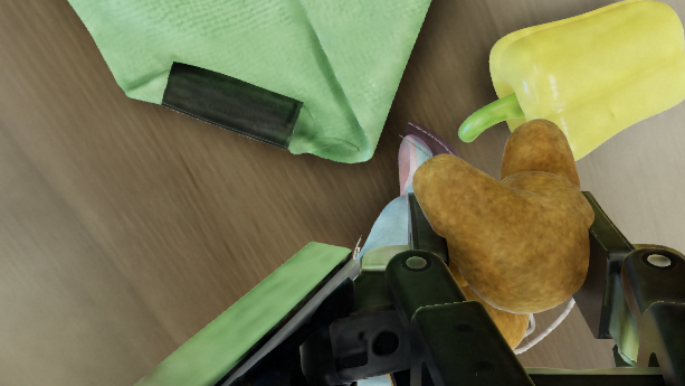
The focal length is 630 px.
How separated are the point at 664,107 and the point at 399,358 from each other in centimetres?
13.1

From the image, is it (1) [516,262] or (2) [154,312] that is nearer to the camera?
(1) [516,262]

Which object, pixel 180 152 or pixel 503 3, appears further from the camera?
pixel 180 152

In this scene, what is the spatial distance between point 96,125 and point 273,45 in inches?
3.01

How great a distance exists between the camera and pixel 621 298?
127mm

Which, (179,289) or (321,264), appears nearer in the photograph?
(321,264)

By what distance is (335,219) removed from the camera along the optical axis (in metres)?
0.255

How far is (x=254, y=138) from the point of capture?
23.2 cm

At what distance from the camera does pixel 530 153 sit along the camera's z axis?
6.30 inches

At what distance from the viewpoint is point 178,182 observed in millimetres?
252

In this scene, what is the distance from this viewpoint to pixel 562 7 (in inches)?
8.66

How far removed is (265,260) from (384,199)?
5.6 centimetres

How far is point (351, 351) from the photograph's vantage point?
0.120 m

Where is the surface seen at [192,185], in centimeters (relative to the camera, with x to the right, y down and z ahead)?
(-5.9, -0.3, 25.2)

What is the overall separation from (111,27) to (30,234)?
0.096 m

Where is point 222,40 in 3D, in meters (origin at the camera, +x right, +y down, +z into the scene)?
(-0.043, -0.055, 0.227)

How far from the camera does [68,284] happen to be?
272mm
